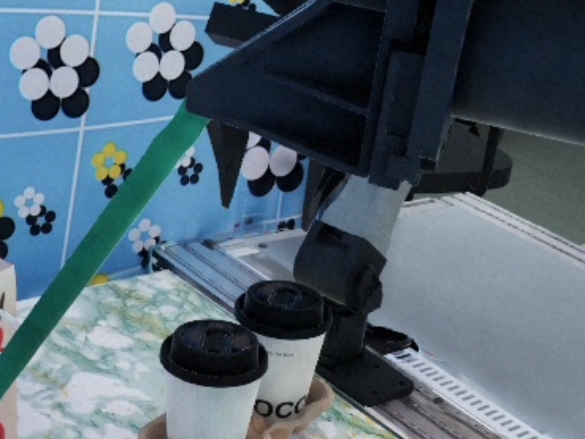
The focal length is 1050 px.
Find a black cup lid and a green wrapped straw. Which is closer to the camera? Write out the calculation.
Black cup lid: at (210, 362), depth: about 84.1 cm
Green wrapped straw: at (108, 227), depth: about 44.4 cm
Compare the depths: 44.4 < 84.1
Closer: green wrapped straw
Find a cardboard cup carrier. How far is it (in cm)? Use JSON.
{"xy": [322, 392], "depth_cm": 101.7}
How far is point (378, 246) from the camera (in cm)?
108.5
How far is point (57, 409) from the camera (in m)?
1.01
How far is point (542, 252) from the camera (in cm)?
152.3
